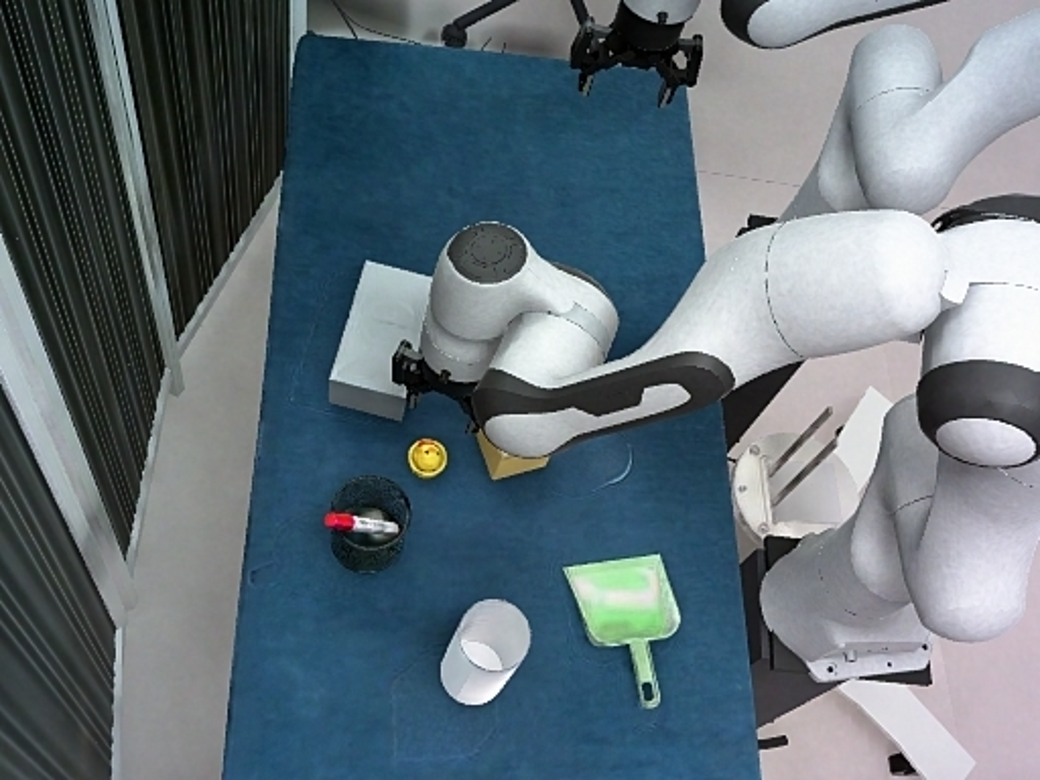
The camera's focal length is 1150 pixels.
width of the tall cylinder at x=484, y=663 - 0.07 meters
the tall cylinder at x=484, y=663 z distance from camera - 1.33 meters
line length the tall cylinder at x=484, y=663 to the light green dustpan at x=638, y=610 - 0.20 meters
